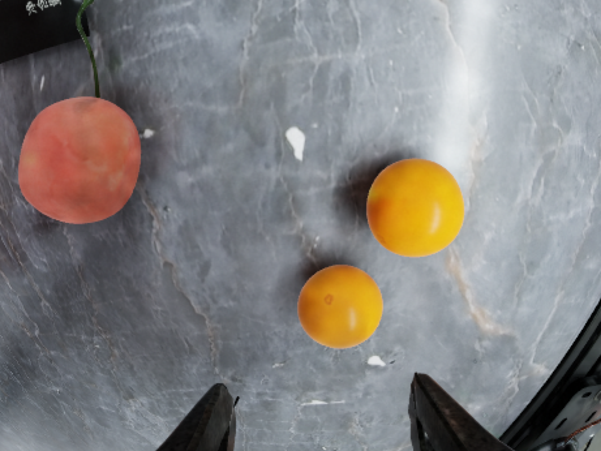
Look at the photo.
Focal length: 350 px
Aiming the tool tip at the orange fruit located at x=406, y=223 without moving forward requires 26 millimeters right and 44 millimeters up.
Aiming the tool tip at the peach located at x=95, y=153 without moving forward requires 62 millimeters left and 70 millimeters up.
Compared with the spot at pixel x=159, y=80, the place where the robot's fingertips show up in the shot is lower.
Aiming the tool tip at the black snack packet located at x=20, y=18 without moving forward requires 108 millimeters left and 123 millimeters up.
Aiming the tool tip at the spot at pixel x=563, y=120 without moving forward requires 102 millimeters right and 77 millimeters up.
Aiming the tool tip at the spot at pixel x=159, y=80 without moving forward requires 53 millimeters left and 87 millimeters up.
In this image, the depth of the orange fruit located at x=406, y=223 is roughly 102 millimeters.
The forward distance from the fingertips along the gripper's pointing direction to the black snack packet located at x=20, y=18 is 48 millimeters.
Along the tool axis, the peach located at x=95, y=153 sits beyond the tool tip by 23 millimeters.
